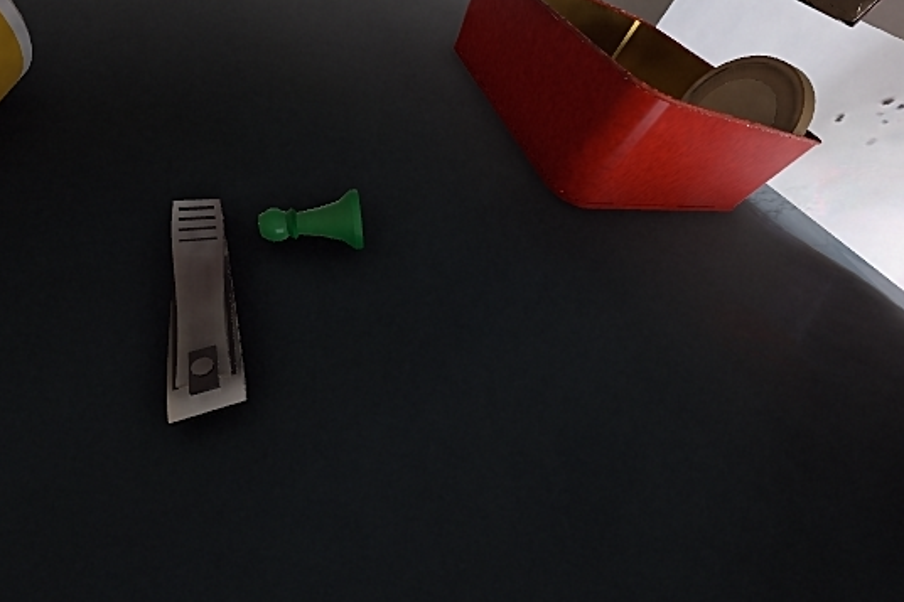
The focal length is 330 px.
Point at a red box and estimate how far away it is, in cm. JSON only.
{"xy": [613, 152], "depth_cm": 13.8}
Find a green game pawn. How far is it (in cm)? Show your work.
Pixel: (346, 228)
Edge pixels: (258, 220), (360, 220)
Size in pixels = 360 - 258 = 102 px
Real size ~ 2.6 cm
Distance = focal length * real size / size in pixels = 330 * 2.6 / 102 = 8.4 cm
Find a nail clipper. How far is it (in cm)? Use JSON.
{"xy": [209, 331], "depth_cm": 6.5}
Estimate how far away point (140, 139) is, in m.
0.098
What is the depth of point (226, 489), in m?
0.058
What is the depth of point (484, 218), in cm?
13.1
